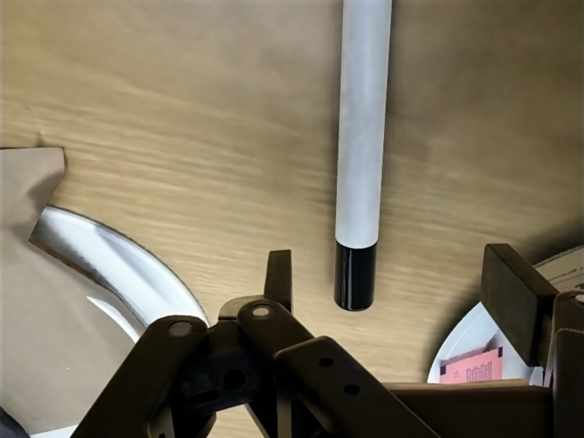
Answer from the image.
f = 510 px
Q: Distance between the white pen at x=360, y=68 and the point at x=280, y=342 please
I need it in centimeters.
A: approx. 10.5 cm
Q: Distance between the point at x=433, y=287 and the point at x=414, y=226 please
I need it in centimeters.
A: approx. 3.8 cm
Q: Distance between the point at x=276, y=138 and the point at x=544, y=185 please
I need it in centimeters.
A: approx. 11.7 cm
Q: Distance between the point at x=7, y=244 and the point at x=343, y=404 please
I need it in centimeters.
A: approx. 17.9 cm
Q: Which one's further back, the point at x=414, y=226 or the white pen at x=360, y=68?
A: the point at x=414, y=226
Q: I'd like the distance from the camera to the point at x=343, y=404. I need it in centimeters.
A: approx. 8.3 cm
